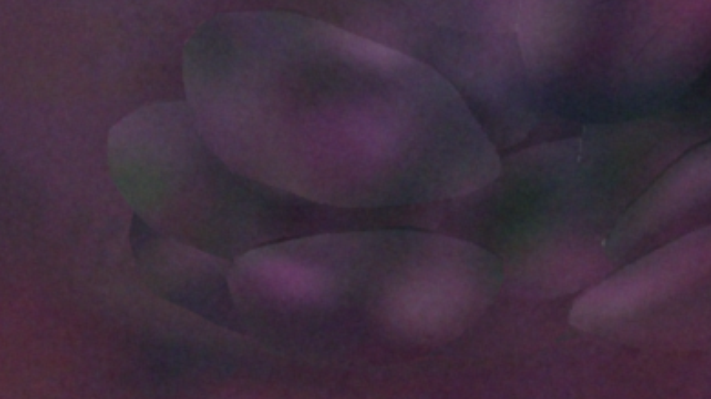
Q: What's the camera depth reading for the surface at [600, 150], in centimeters? Round it.
A: around 16 centimetres
Q: What's the camera depth reading for the surface at [578, 250], in centimeters? Round it.
A: around 18 centimetres
Q: What's the camera depth reading for the surface at [20, 350], in centimeters? Round it.
A: around 20 centimetres
Q: What's the camera depth reading for the surface at [378, 124], in centimeters? Round it.
A: around 16 centimetres
Q: What's the camera depth reading for the surface at [285, 312], in centimeters? Round it.
A: around 19 centimetres
Q: What's the camera depth reading for the surface at [403, 79], in centimeters? Round it.
A: around 15 centimetres
Q: What's the length of the vector from the surface at [578, 250] to the surface at [403, 79], in centimeters? Round it.
A: around 6 centimetres
Q: Could you estimate how far the surface at [161, 186] is from the camera, in centimeters? Round it.
A: around 17 centimetres
